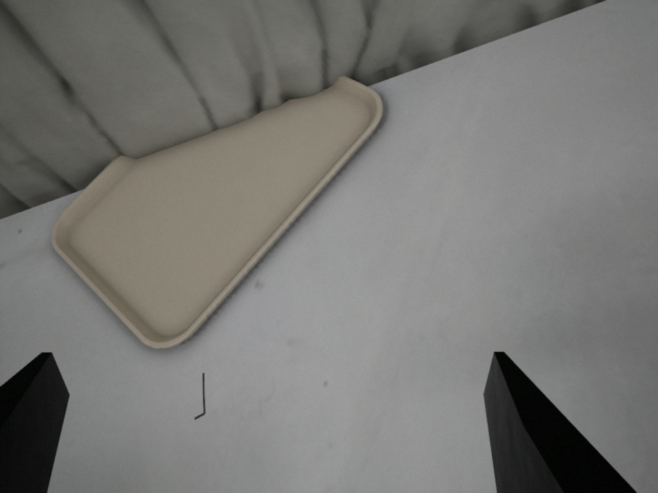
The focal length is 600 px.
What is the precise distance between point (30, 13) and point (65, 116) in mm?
94

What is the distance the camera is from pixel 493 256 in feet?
1.268

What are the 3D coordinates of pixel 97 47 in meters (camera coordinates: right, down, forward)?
(-0.162, -0.140, 0.422)

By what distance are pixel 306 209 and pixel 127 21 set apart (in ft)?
0.585

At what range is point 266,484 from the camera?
0.363 m

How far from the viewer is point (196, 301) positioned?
438mm

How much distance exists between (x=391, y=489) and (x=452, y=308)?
114 millimetres

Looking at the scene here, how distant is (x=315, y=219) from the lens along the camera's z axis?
1.451ft

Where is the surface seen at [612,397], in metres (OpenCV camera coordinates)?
(0.154, 0.082, 0.328)

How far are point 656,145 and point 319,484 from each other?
30.0 cm

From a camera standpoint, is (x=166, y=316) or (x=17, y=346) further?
(x=17, y=346)

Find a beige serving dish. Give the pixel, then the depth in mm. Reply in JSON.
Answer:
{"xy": [200, 205], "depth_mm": 480}

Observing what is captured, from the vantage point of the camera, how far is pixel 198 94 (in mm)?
475

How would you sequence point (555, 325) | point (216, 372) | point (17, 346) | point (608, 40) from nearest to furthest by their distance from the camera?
point (555, 325) < point (216, 372) < point (608, 40) < point (17, 346)

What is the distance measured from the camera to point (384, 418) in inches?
14.18

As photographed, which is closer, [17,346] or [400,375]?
[400,375]

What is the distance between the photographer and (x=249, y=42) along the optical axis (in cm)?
44.2

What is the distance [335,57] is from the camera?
1.532 feet
